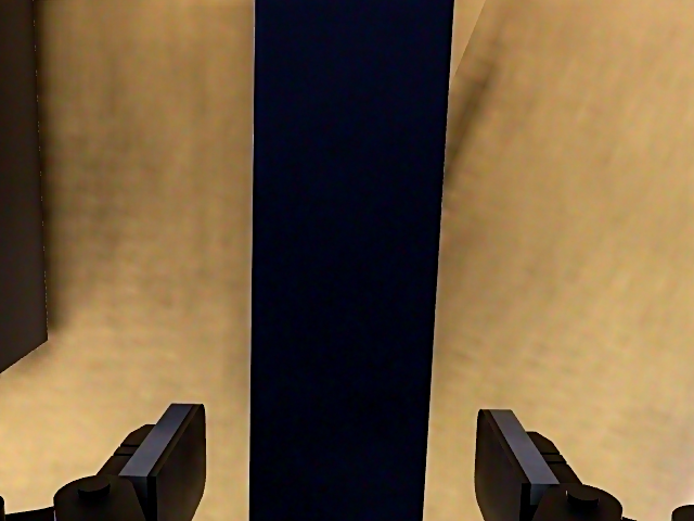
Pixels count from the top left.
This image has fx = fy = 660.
the point at (40, 316) offset from gripper (L/R) - Left: 88 millimeters.
the point at (40, 316) forward offset from the jaw tips along the tool axis - 46 millimeters.
the point at (192, 214) from fingertips, gripper axes - Left: 45 millimeters; up: 49 millimeters; forward: 54 millimeters.
end effector approach distance the point at (622, 38) - 57 millimeters.
tool-frame planar gripper move to the point at (622, 38) - Right: 81 millimeters; up: 99 millimeters.
Gripper-view vertical move to the point at (40, 316) - Up.
